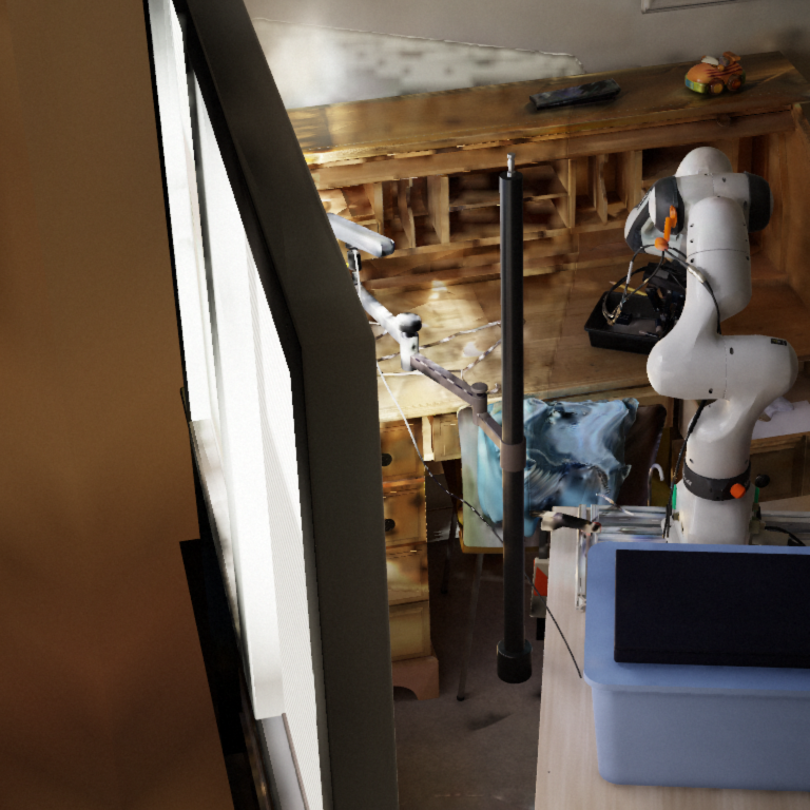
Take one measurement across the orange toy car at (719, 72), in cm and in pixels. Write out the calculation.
Physical size ≈ 12.2 cm
Edges: (684, 79), (742, 69)
Apparent size = √((742 − 684)² + (79 − 69)²) = 59 px
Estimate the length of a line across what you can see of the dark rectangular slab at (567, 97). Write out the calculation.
Physical size ≈ 18.8 cm
Edges: (533, 105), (621, 87)
Apparent size = √((621 − 533)² + (105 − 87)²) = 90 px
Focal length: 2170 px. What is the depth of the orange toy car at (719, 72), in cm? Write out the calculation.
Distance = focal length × physical size / apparent size = 2170 × 12.2 / 59 = 448.7 cm
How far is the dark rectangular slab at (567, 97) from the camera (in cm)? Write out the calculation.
Distance = focal length × physical size / apparent size = 2170 × 18.8 / 90 = 453.3 cm
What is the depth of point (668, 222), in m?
3.793
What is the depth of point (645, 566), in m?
3.459
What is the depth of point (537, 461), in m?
4.168
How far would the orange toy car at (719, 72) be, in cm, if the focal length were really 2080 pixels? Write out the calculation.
Distance = focal length × physical size / apparent size = 2080 × 12.2 / 59 = 430.1 cm
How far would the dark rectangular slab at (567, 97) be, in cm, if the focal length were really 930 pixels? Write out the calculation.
Distance = focal length × physical size / apparent size = 930 × 18.8 / 90 = 194.3 cm
